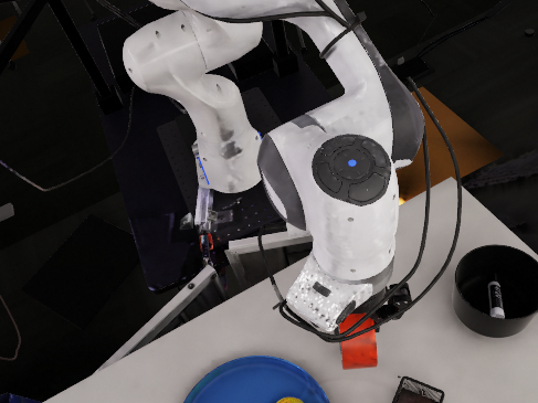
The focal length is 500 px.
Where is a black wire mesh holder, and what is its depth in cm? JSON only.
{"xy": [422, 391], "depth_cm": 72.1}
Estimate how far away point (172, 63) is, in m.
0.849
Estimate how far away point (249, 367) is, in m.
0.815
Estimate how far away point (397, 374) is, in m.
0.770
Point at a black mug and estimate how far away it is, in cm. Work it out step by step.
Position in the image: (529, 298)
Edge pixels: (469, 328), (533, 258)
Span in pixels = √((533 − 469)² + (328 − 258)²) = 95 px
Real span ≈ 14.0 cm
Distance from the camera = focal length × real span ÷ span in pixels = 500 × 14.0 ÷ 95 = 73.7 cm
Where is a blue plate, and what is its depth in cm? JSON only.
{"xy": [227, 391], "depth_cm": 79.9}
